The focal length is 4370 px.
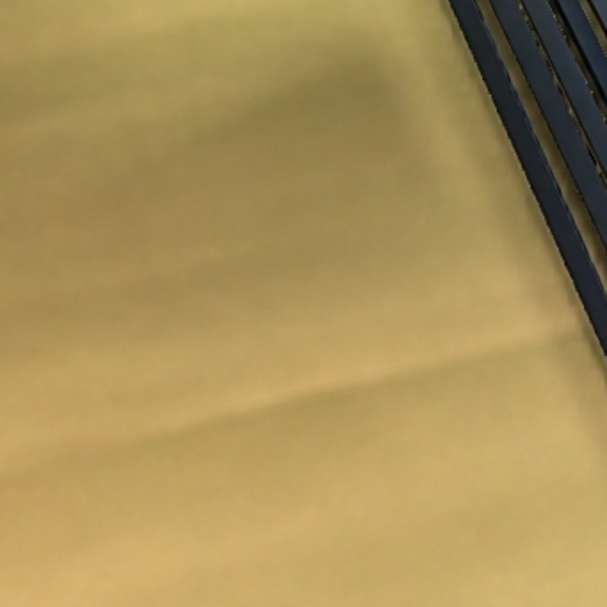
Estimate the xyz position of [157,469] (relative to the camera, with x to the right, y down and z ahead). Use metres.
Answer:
(-0.015, 0.017, 0.440)

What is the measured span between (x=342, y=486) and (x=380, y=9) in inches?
2.62

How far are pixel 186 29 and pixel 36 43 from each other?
0.67 inches

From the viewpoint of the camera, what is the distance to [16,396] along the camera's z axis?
442 millimetres

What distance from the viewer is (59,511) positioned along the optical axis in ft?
1.42

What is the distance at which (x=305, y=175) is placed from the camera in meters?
0.47

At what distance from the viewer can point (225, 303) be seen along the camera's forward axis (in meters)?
0.46

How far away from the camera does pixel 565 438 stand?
453mm

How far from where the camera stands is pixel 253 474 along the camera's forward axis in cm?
44.2

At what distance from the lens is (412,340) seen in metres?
0.46

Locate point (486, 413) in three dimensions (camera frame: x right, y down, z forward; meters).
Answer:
(0.019, 0.011, 0.453)

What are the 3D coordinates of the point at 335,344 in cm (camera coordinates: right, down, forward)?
(0.3, 0.4, 45.4)

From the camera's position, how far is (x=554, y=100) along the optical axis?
1.569 ft

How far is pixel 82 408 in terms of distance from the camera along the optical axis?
44.2 centimetres
